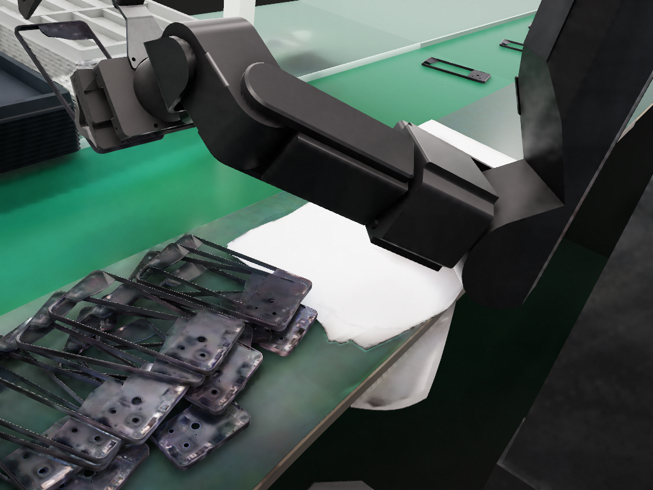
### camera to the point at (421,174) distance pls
About 46.4 cm.

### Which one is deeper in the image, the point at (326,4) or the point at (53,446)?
The point at (326,4).

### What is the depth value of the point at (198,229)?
About 76.5 cm.

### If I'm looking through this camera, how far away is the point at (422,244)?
About 49.3 cm.

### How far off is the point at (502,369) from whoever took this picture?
About 168.7 cm.

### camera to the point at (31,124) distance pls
About 80.6 cm.

